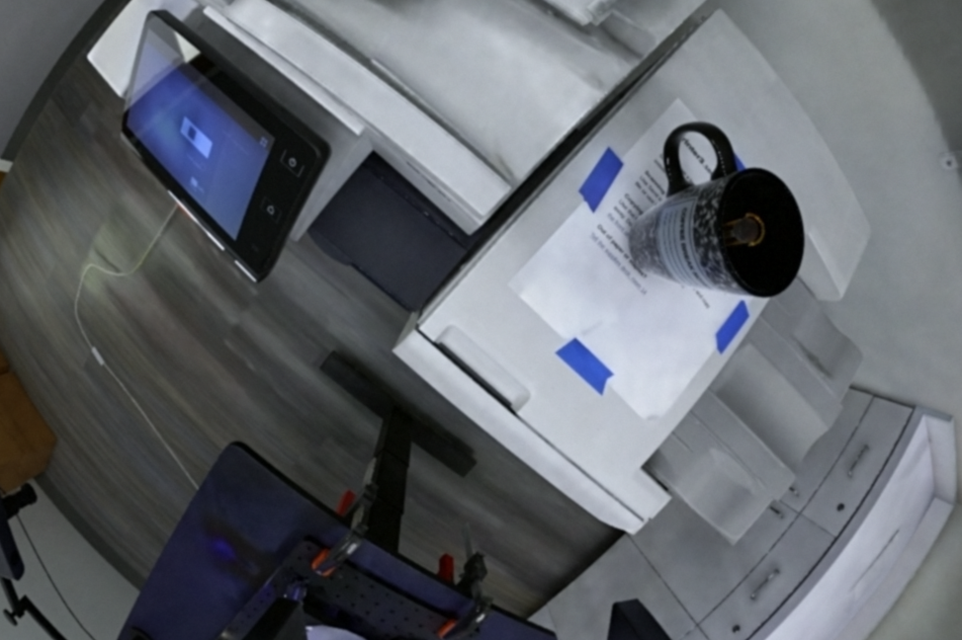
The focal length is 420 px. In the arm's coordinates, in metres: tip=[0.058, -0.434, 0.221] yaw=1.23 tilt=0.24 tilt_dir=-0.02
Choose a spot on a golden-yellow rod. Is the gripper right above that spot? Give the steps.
Golden-yellow rod: at (752, 226)
Where the gripper would land: (437, 378)
Gap right in the image ≈ 0.171 m
Gap up in the image ≈ 0.130 m
Image right, in the arm's axes = (cos(yaw), sin(yaw)) = (cos(1.23), sin(1.23)) = (0.334, 0.942)
Image up, in the arm's axes = (-sin(yaw), cos(yaw)) = (-0.942, 0.334)
Move = gap right × image right + gap up × image up = 0.171 × (0.334, 0.942) + 0.130 × (-0.942, 0.334) = (-0.065, 0.205) m
Goal = tip + move = (0.058, -0.434) + (-0.065, 0.205) = (-0.007, -0.229) m
Length of the move = √((-0.065)² + 0.205²) = 0.215 m
Lined up (within 0.02 m)? 0.215 ≥ 0.02, so no
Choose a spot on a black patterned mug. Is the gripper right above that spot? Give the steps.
Black patterned mug: at (680, 251)
Where the gripper would land: (437, 378)
Gap right in the image ≈ 0.170 m
Gap up in the image ≈ 0.117 m
Image right, in the arm's axes = (cos(yaw), sin(yaw)) = (cos(1.23), sin(1.23)) = (0.334, 0.942)
Image up, in the arm's axes = (-sin(yaw), cos(yaw)) = (-0.942, 0.334)
Move = gap right × image right + gap up × image up = 0.170 × (0.334, 0.942) + 0.117 × (-0.942, 0.334) = (-0.053, 0.199) m
Goal = tip + move = (0.058, -0.434) + (-0.053, 0.199) = (0.005, -0.235) m
Length of the move = √((-0.053)² + 0.199²) = 0.206 m
Lined up (within 0.02 m)? 0.206 ≥ 0.02, so no
